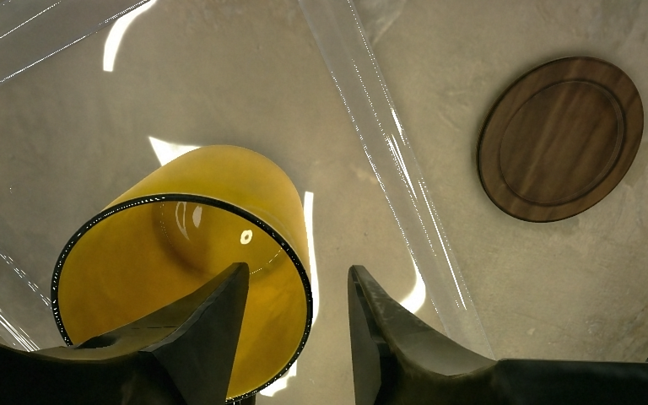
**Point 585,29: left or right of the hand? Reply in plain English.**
Right, that's it.

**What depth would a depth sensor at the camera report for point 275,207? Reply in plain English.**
141 millimetres.

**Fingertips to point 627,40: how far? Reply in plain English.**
I estimate 202 millimetres.

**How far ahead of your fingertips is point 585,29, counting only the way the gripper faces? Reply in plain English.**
114 millimetres from the fingertips.

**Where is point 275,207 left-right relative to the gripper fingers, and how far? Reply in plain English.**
Should be 8 millimetres to the left.

